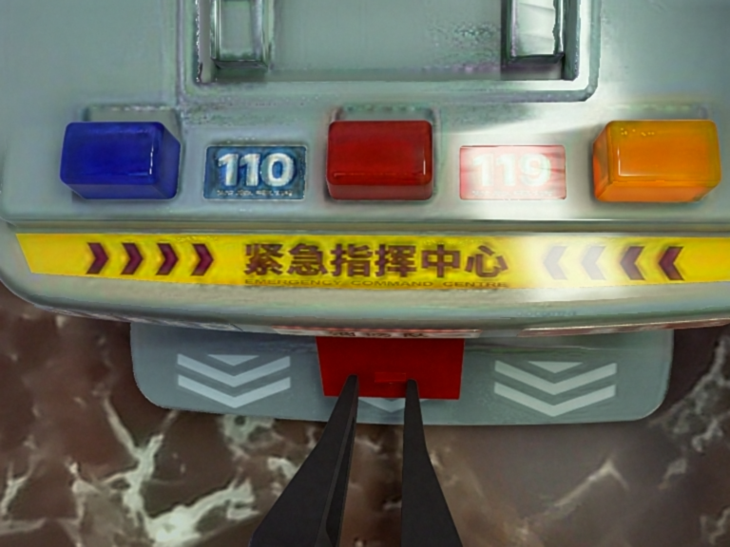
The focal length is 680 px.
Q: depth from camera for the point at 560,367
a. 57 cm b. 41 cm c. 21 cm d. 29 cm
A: d.
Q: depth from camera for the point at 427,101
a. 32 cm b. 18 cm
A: b.
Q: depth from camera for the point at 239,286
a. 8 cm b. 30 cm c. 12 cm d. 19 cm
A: d.
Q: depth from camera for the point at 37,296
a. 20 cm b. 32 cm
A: a.
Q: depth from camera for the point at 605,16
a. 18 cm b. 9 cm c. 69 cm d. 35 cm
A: a.
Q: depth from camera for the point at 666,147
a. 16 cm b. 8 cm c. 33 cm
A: a.
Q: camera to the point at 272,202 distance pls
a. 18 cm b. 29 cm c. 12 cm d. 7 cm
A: a.
